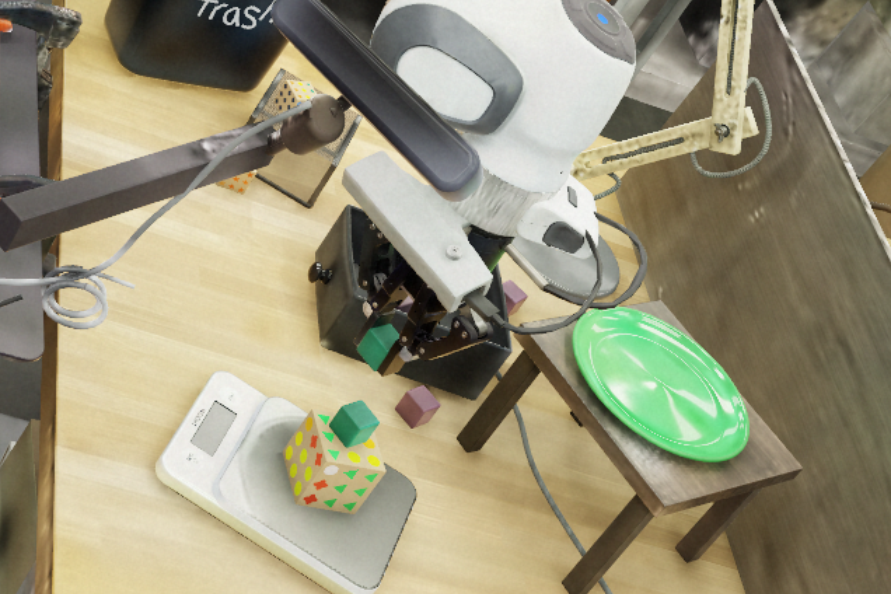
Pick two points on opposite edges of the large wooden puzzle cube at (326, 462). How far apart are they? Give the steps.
Real span ~ 7.9 cm
Edges: (291, 438), (371, 493)
Apparent span = sqrt((371 - 291)**2 + (493 - 438)**2) = 97 px
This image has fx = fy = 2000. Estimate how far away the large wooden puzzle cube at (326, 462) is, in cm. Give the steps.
Distance = focal length * real span / apparent span = 2000 * 7.9 / 97 = 162.9 cm
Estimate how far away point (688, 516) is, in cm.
187.4
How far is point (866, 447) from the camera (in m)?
1.739
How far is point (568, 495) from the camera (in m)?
1.820
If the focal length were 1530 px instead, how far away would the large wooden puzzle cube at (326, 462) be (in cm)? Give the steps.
Distance = focal length * real span / apparent span = 1530 * 7.9 / 97 = 124.6 cm
